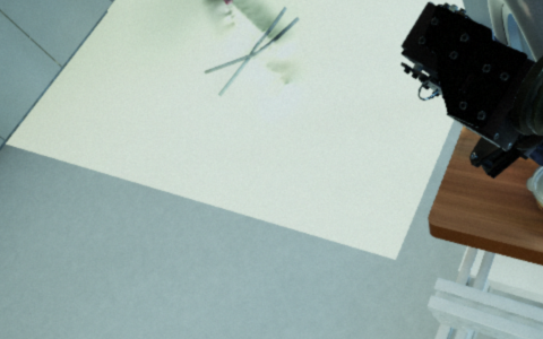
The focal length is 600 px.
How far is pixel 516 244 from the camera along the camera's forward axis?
69.7 cm

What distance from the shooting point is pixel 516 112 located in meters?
0.29

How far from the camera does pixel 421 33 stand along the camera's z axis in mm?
341

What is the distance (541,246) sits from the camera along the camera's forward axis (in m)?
0.68

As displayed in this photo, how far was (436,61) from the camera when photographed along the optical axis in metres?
0.33

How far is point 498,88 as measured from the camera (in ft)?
0.99
